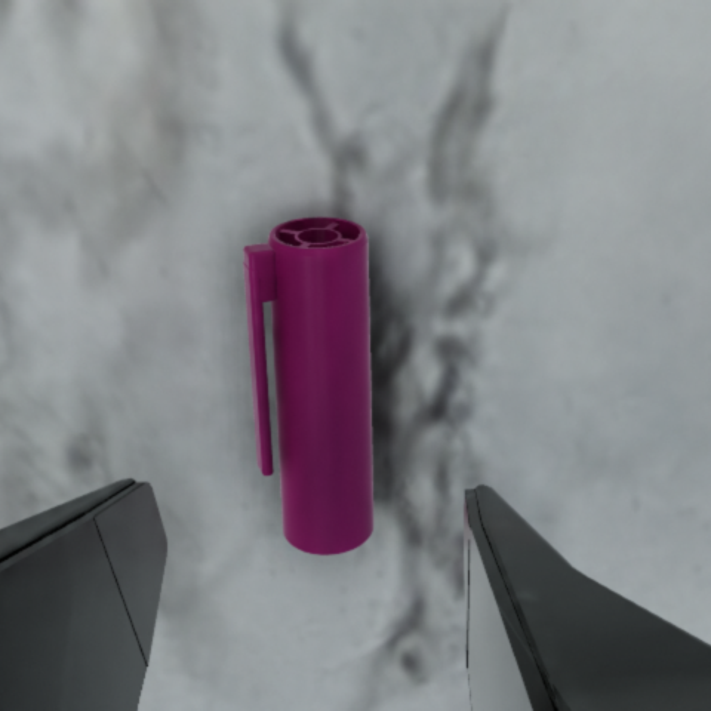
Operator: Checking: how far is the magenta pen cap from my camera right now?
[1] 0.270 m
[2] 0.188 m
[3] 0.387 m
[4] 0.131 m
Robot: 4
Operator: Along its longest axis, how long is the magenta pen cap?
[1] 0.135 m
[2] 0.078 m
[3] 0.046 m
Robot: 3
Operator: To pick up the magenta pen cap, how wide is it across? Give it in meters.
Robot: 0.015 m
